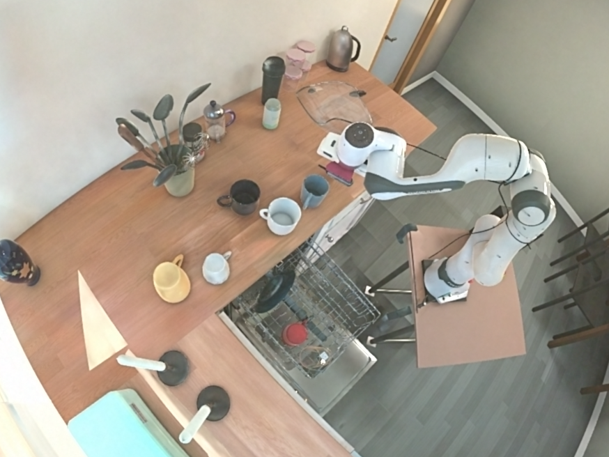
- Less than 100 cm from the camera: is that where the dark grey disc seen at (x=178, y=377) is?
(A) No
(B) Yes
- B
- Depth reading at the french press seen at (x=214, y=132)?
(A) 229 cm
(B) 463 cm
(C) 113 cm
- C
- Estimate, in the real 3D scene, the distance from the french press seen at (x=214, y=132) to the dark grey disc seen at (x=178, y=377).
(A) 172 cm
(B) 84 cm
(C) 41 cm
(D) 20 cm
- B
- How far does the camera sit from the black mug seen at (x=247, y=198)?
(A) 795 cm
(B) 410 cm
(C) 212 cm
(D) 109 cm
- D
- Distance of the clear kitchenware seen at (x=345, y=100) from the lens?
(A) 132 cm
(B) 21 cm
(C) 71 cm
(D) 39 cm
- A
